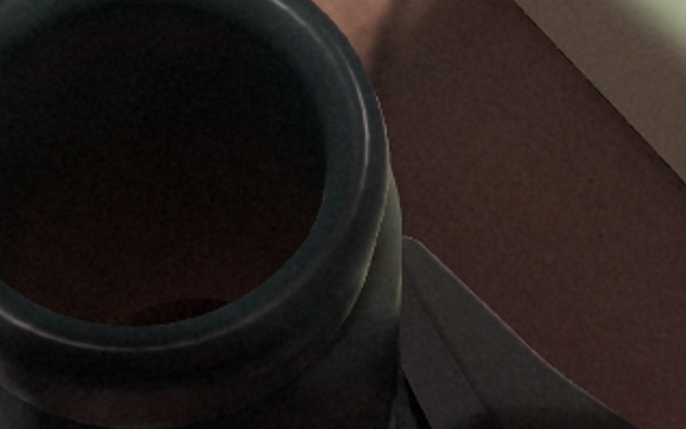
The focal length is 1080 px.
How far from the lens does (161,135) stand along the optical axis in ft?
0.315

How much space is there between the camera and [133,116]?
0.297 feet

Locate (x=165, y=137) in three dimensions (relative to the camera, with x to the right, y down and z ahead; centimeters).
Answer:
(-1.6, -0.7, 9.7)

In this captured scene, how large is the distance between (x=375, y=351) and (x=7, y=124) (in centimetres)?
3.1

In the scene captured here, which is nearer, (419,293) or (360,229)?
(360,229)

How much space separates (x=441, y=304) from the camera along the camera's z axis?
0.097m

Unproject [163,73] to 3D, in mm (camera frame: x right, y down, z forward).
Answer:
(-14, -11, 83)

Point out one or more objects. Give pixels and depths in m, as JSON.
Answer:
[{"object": "dark tapered hollow cylinder", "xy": [105, 73], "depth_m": 0.081}]

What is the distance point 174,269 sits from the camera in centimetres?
14.6

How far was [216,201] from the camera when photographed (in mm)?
115

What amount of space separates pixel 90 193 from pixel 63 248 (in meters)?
0.011

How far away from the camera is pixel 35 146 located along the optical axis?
0.085 meters

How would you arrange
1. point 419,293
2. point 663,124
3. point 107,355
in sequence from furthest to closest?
point 663,124, point 419,293, point 107,355

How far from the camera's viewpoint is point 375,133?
6.4 centimetres

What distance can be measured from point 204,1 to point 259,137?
25 mm

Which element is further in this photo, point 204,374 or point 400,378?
point 400,378

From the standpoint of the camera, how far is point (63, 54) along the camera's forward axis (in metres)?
0.075
